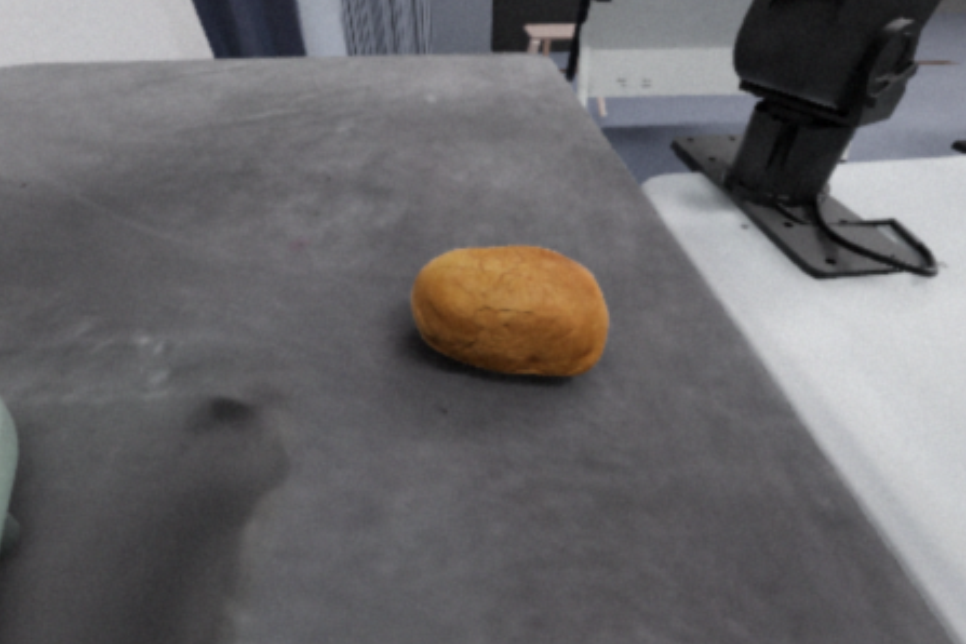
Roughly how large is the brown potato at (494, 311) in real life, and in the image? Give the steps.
Physical size: about 8.8 cm
Opposite edges: (412, 311), (606, 311)
Size in pixels = 606 - 412 = 194 px
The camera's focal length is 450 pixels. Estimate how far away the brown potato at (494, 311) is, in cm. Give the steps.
Depth = focal length * physical size / size in pixels = 450 * 8.8 / 194 = 20.4 cm
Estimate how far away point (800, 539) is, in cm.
15.9
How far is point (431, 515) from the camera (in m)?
0.166
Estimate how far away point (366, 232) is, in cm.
31.0
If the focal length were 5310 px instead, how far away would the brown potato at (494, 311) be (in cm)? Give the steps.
Depth = focal length * physical size / size in pixels = 5310 * 8.8 / 194 = 240.9 cm
